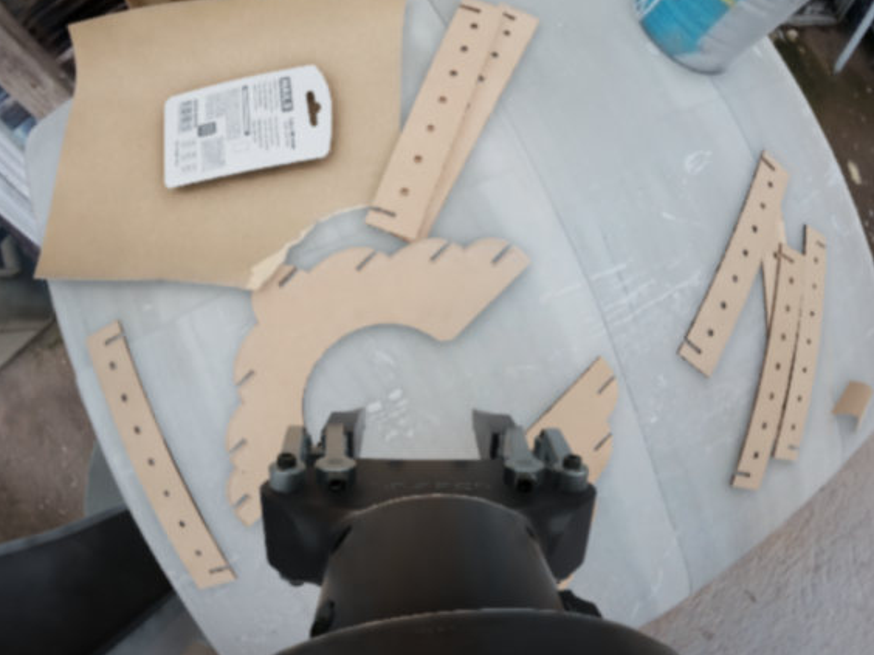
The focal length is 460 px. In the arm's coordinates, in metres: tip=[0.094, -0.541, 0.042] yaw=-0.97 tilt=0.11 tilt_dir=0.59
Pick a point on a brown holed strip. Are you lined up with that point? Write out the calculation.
Brown holed strip: at (733, 259)
Going straight down, the gripper lands at: (415, 400)
Gap right in the image ≈ 0.236 m
Gap up in the image ≈ 0.100 m
Image right, in the arm's axes = (cos(yaw), sin(yaw)) = (cos(-0.97), sin(-0.97)) = (0.565, -0.825)
Image up, in the arm's axes = (-sin(yaw), cos(yaw)) = (0.825, 0.565)
Move = gap right × image right + gap up × image up = 0.236 × (0.565, -0.825) + 0.100 × (0.825, 0.565) = (0.216, -0.138) m
Goal = tip + move = (0.094, -0.541) + (0.216, -0.138) = (0.310, -0.679) m
Length of the move = √(0.216² + (-0.138)²) = 0.256 m
Lined up (within 0.02 m)? 0.256 ≥ 0.02, so no
